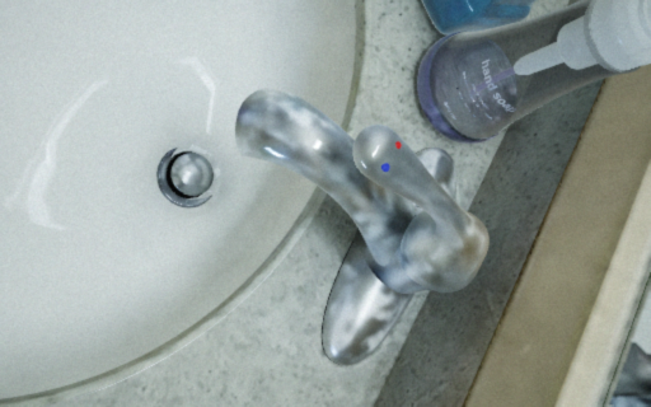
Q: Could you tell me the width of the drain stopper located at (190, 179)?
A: 3.4 cm
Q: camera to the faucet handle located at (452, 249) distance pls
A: 28.3 cm
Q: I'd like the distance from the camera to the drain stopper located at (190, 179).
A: 47.4 cm
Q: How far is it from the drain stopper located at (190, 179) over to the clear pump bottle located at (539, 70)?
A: 28.2 cm
